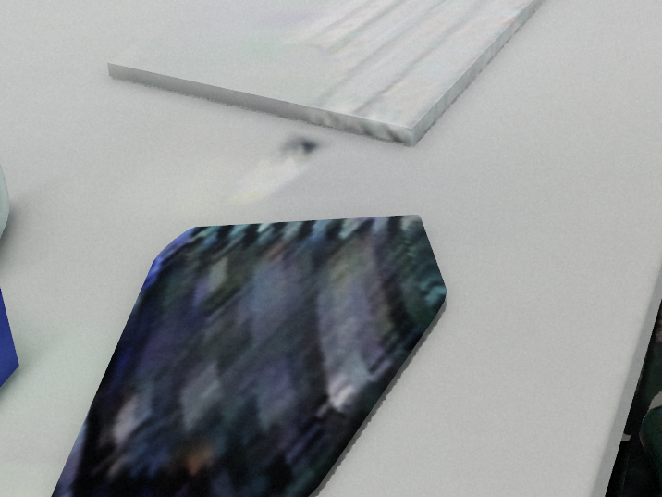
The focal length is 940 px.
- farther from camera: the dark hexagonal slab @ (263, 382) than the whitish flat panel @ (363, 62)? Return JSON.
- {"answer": false}
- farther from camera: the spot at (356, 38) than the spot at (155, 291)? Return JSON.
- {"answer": true}
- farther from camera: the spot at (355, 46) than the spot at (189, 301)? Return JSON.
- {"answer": true}
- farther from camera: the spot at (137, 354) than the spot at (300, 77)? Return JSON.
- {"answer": false}
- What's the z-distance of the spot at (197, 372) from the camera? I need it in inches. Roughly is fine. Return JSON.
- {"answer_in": 8}
